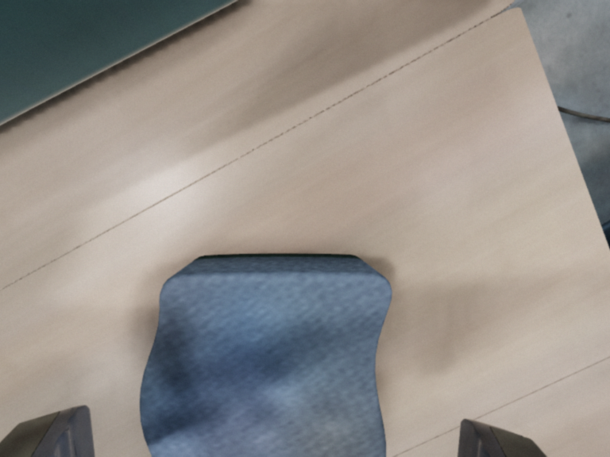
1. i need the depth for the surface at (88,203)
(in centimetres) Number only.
9.0
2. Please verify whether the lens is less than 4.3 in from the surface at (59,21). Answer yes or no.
yes
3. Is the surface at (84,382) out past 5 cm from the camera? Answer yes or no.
yes
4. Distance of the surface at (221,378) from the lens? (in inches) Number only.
2.9
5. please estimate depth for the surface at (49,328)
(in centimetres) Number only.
9.4
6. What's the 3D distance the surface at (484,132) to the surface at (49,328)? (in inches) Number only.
7.5
